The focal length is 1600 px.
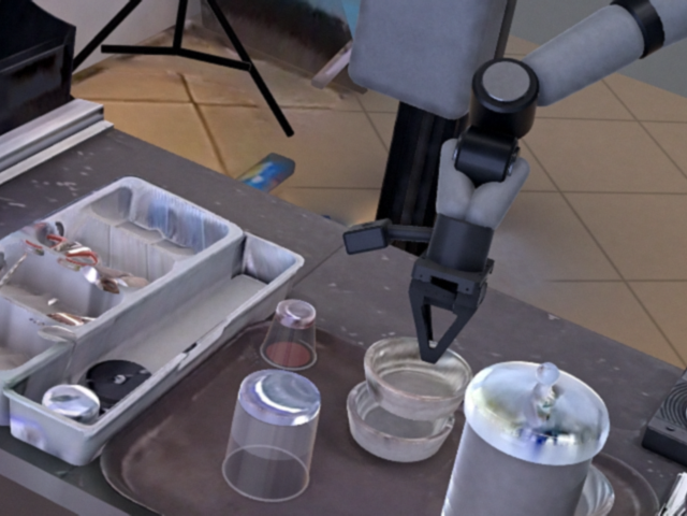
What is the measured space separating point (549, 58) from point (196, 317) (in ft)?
1.49

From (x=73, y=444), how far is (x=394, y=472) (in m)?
0.30

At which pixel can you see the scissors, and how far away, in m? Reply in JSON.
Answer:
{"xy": [85, 253], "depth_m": 1.659}

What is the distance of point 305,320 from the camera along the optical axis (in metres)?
1.60

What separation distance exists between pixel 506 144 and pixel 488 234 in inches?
3.41

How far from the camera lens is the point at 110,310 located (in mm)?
1555

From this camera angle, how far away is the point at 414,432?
5.073ft

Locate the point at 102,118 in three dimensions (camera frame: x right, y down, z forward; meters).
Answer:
(-0.302, -0.174, 2.004)

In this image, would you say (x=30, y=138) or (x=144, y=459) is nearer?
(x=144, y=459)

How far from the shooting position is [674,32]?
5.105 feet

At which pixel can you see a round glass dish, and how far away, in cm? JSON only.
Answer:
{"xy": [415, 398], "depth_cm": 146.1}

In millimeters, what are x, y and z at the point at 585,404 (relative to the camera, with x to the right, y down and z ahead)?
(191, 116, 1256)

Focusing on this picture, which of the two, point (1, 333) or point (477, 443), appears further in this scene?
point (1, 333)

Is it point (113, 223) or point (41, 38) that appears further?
point (41, 38)

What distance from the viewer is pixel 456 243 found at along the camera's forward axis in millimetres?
1491

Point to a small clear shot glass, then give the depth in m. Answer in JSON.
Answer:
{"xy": [284, 333], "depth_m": 1.601}

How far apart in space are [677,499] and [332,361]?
372mm

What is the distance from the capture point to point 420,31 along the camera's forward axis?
1.97 m

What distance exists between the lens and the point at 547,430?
1221 mm

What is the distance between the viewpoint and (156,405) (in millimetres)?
1503
